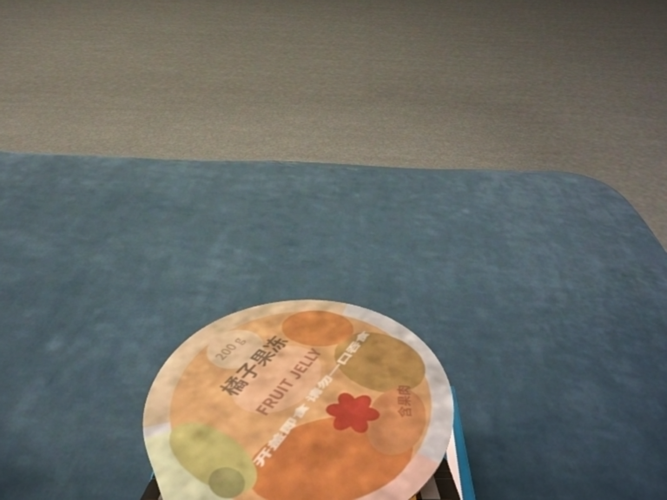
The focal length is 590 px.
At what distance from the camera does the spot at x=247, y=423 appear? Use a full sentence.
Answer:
The distance from the camera to the spot at x=247, y=423 comes out to 16.4 cm.
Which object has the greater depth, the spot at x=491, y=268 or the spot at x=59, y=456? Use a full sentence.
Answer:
As for the spot at x=491, y=268 and the spot at x=59, y=456, the farther away is the spot at x=491, y=268.
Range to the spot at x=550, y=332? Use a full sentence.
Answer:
The distance from the camera to the spot at x=550, y=332 comes out to 40.0 cm.
